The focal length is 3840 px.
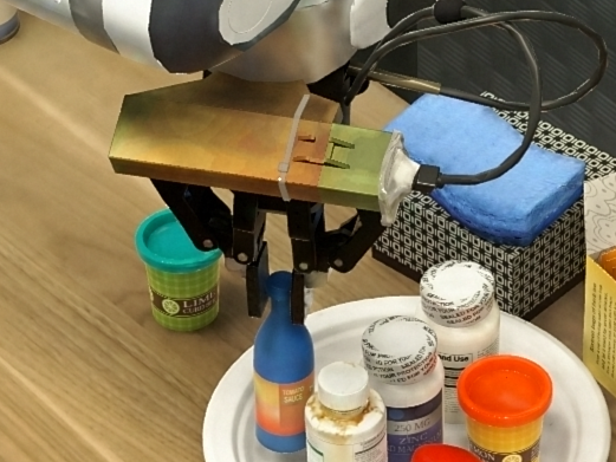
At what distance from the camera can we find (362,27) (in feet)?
6.085

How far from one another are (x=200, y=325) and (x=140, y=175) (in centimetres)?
33.3

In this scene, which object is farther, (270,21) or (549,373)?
(549,373)

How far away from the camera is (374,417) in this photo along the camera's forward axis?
78.08 inches

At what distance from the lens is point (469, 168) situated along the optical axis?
2.134m

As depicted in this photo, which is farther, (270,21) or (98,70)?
(98,70)

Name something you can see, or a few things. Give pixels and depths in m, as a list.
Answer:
- teal lidded tub (199, 291): 2.139 m
- supplement bottle (356, 447): 1.982 m

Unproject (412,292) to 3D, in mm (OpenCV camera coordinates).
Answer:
(59, 35, 2179)

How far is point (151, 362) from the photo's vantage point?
2139 millimetres

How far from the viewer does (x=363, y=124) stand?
230.0 cm

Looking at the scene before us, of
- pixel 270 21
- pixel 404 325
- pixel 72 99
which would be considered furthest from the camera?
pixel 72 99

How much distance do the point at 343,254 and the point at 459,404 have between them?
6.63 inches

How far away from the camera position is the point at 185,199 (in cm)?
194.8

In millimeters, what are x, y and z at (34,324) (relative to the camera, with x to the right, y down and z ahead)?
(-154, 53, 2167)

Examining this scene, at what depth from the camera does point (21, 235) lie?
7.310ft

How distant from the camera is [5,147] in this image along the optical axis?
2293 mm

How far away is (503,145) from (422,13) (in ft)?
1.119

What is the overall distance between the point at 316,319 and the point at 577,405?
15.8cm
